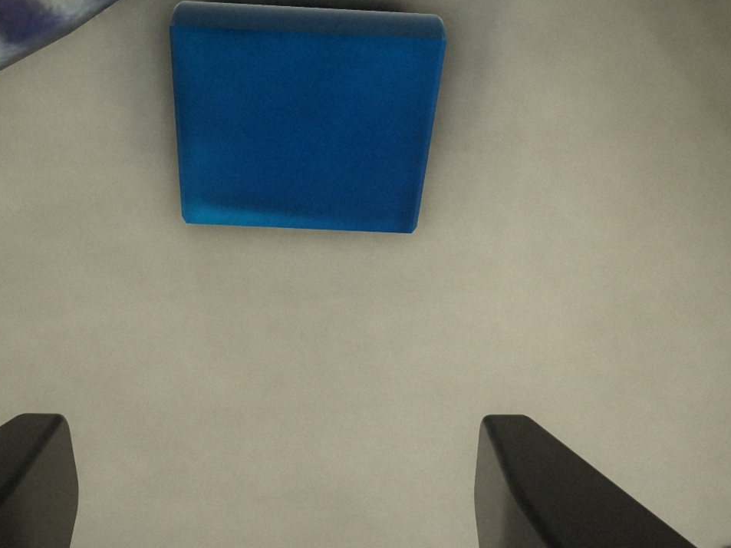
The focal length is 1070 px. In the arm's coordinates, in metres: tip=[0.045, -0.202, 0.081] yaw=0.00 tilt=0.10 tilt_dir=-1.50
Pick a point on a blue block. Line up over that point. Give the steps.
Blue block: at (258, 143)
Going straight down, the gripper lands at: (286, 196)
Error right in the picture ≈ -0.003 m
Error up in the picture ≈ 0.009 m
Picture right, in the arm's axes = (cos(yaw), sin(yaw)) = (cos(0.00), sin(0.00)) = (1.000, 0.000)
Picture up, in the arm's axes = (-sin(yaw), cos(yaw)) = (0.000, 1.000)
Move = error right × picture right + error up × picture up = -0.003 × (1.000, 0.000) + 0.009 × (0.000, 1.000) = (-0.003, 0.009) m
Goal = tip + move = (0.045, -0.202) + (-0.003, 0.009) = (0.042, -0.193) m
Distance to move = √((-0.003)² + 0.009²) = 0.009 m
Lined up before moving (within 0.02 m)? 0.009 < 0.02, so yes
